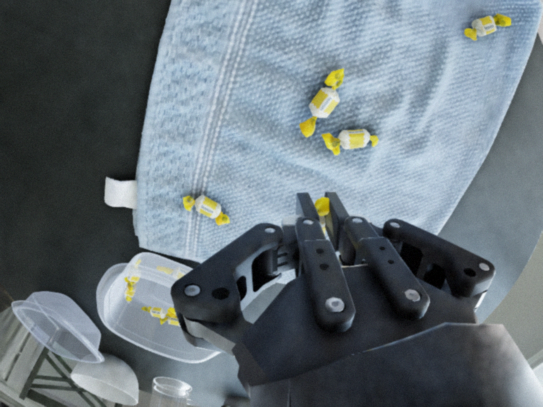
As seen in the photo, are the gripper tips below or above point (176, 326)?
above
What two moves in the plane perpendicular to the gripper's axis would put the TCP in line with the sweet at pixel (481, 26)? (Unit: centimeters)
right: 16.1 cm, up: 15.1 cm
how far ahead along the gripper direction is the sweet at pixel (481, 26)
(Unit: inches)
roughly 1.8 in
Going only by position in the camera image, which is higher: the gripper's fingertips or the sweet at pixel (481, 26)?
the sweet at pixel (481, 26)
